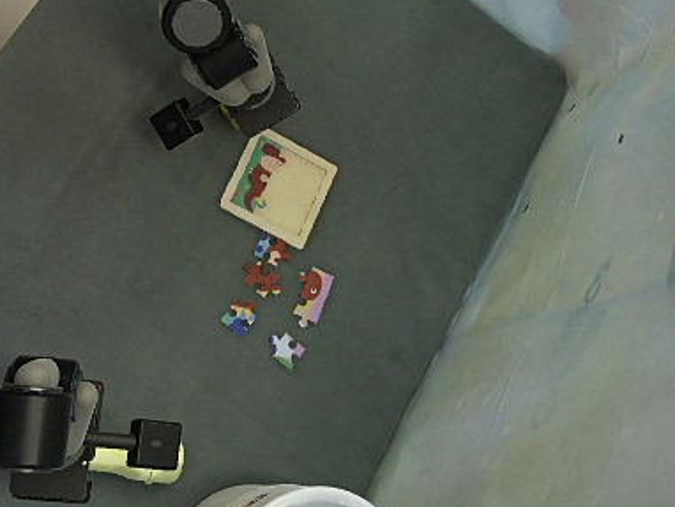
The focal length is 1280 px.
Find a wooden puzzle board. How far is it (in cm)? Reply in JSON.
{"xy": [281, 214], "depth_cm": 146.3}
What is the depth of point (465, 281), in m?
1.542
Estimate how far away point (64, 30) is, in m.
1.415
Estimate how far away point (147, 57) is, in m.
1.447
